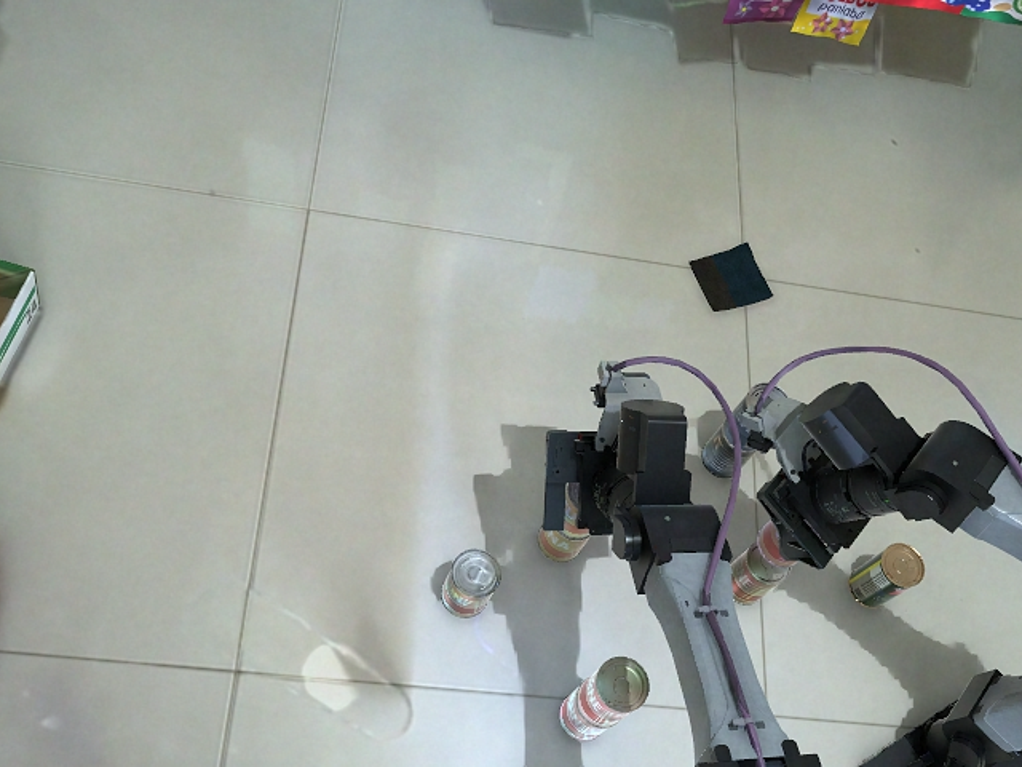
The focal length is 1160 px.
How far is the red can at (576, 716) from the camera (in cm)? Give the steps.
Physical size ≈ 5.1 cm
Edge pixels: (563, 699), (593, 739)
Size in the image = √((593 - 563)² + (739 - 699)²) = 50 px
Depth = focal length × physical size / size in the image = 1160 × 5.1 / 50 = 118.3 cm
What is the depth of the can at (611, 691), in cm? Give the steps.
Physical size ≈ 4.9 cm
Edge pixels: (595, 672), (629, 712)
Size in the image = √((629 - 595)² + (712 - 672)²) = 52 px
Depth = focal length × physical size / size in the image = 1160 × 4.9 / 52 = 109.3 cm
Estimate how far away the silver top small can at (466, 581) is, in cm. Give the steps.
Physical size ≈ 5.1 cm
Edge pixels: (448, 572), (492, 594)
Size in the image = √((492 - 448)² + (594 - 572)²) = 49 px
Depth = focal length × physical size / size in the image = 1160 × 5.1 / 49 = 120.7 cm
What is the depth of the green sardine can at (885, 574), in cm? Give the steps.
Physical size ≈ 5.2 cm
Edge pixels: (874, 556), (898, 595)
Size in the image = √((898 - 874)² + (595 - 556)²) = 46 px
Depth = focal length × physical size / size in the image = 1160 × 5.2 / 46 = 131.1 cm
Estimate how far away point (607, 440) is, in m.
1.111
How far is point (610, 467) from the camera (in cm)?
109.9
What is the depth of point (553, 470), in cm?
112.2
